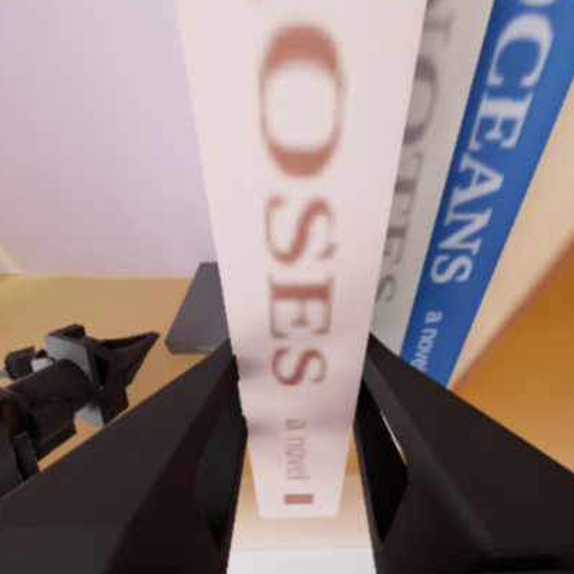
The segment joining pixel (191, 526) and the pink book near (319, 175) has a length of 2.6 in.
The pink book near (319, 175) sits 1.8 in from the camera.
The camera is separated from pixel (101, 437) by 1.9 in.
The estimated depth of pixel (428, 302) from the camera is 4.7 in.
In camera coordinates, pixel (191, 526) has a depth of 2.1 in.
